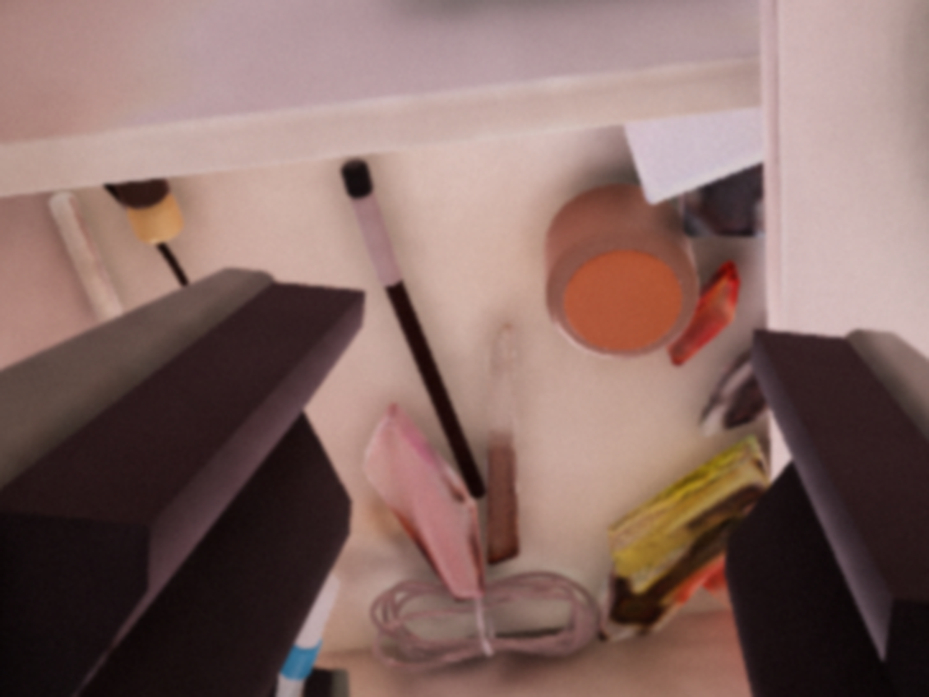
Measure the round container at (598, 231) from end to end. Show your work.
Real size ≈ 5.0 cm
Endpoints: (621, 183), (621, 359)
Size in pixels = 359 - 183 = 176 px
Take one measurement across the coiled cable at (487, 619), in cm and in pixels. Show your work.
Real size ≈ 7.8 cm
Endpoints: (375, 627), (594, 613)
Size in pixels = √((594 - 375)² + (627 - 613)²) = 219 px
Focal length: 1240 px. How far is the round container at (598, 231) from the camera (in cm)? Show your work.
Distance from the camera = focal length · real size / size in pixels = 1240 · 5.0 / 176 = 35.2 cm
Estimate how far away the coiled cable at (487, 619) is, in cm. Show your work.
Distance from the camera = focal length · real size / size in pixels = 1240 · 7.8 / 219 = 44.2 cm
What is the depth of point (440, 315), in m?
0.376
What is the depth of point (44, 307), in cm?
33.4
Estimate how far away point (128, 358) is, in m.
0.073
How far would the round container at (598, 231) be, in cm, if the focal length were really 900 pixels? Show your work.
Distance from the camera = focal length · real size / size in pixels = 900 · 5.0 / 176 = 25.6 cm
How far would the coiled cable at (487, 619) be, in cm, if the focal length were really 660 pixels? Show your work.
Distance from the camera = focal length · real size / size in pixels = 660 · 7.8 / 219 = 23.5 cm
